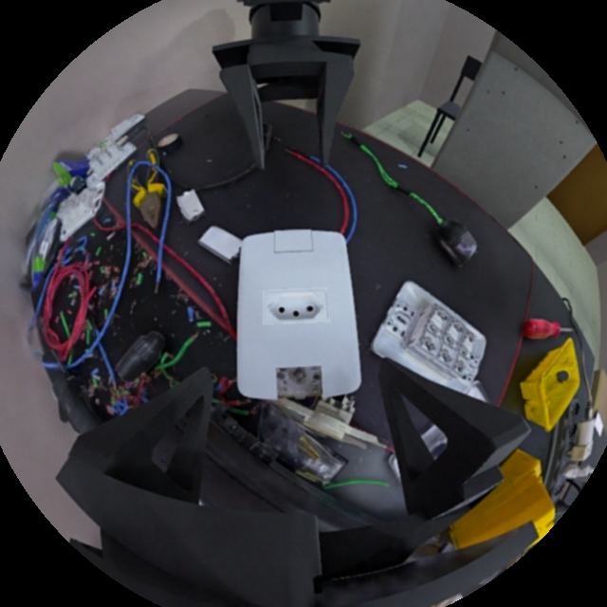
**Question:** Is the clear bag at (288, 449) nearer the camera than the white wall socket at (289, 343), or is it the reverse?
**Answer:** The white wall socket is closest.

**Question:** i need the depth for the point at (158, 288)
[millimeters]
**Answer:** The depth is 208 mm.

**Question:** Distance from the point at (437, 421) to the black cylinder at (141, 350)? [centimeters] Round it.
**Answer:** Straight line: 21 cm.

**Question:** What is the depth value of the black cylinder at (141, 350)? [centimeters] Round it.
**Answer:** Maybe 17 cm.

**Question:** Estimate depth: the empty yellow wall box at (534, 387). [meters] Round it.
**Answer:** Roughly 0.15 m.

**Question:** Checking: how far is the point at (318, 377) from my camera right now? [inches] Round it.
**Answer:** It's about 5 in away.

